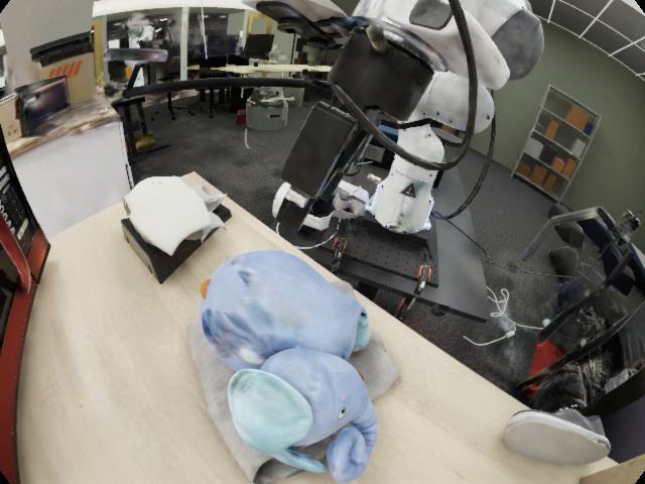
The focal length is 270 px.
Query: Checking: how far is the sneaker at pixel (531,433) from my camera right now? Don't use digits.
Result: two hundred eight millimetres
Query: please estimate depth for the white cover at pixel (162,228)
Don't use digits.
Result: three hundred thirty-four millimetres
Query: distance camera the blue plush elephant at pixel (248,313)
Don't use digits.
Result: two hundred ten millimetres
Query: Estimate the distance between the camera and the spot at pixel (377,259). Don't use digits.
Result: six hundred thirty-nine millimetres
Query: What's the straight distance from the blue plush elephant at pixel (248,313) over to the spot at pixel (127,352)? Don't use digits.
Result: two hundred twenty-one millimetres
